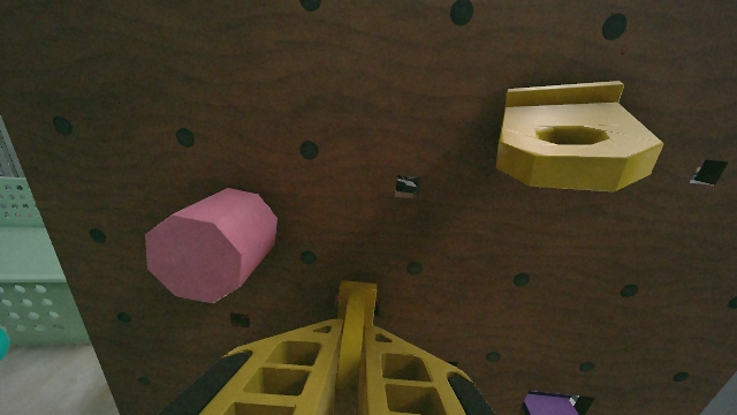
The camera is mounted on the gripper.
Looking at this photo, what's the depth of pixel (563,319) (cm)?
~10.5 centimeters

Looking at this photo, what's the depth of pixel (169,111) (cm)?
~8.2 centimeters

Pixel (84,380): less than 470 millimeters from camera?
yes

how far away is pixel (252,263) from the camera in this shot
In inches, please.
~2.9 inches

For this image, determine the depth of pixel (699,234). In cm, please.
~8.9 centimeters

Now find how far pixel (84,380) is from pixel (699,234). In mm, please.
~397 millimeters

